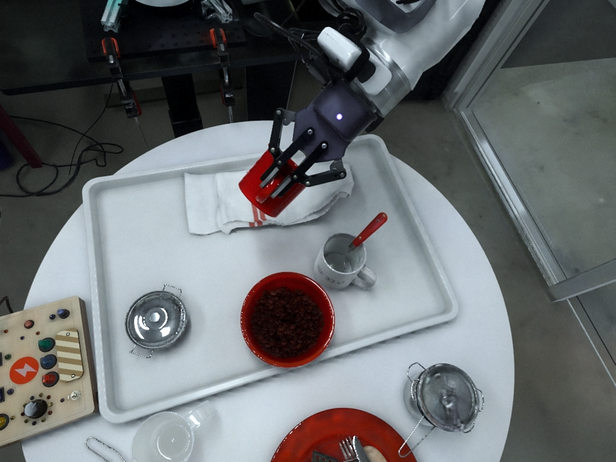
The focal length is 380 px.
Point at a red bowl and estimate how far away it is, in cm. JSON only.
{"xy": [254, 294], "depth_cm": 66.2}
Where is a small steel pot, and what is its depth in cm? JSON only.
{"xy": [161, 291], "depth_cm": 65.5}
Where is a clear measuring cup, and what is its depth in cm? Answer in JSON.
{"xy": [160, 439], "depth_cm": 59.7}
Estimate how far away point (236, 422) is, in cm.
62.3
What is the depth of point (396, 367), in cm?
69.6
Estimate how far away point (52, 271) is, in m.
0.686
